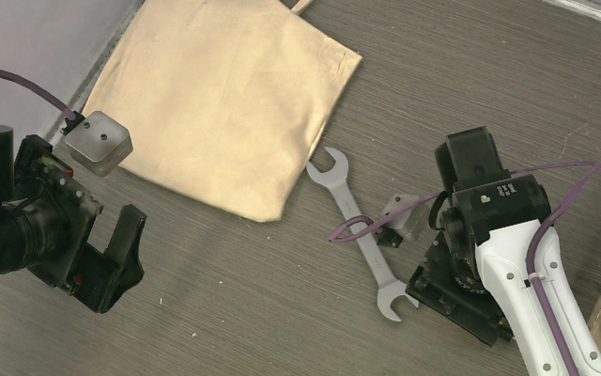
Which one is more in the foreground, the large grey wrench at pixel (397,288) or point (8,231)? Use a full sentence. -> For the large grey wrench at pixel (397,288) versus point (8,231), closer to the camera is point (8,231).
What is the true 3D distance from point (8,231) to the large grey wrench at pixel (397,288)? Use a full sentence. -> The distance separating point (8,231) and the large grey wrench at pixel (397,288) is roughly 0.47 m.
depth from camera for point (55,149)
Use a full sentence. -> The camera's distance to point (55,149) comes out to 1.36 m.
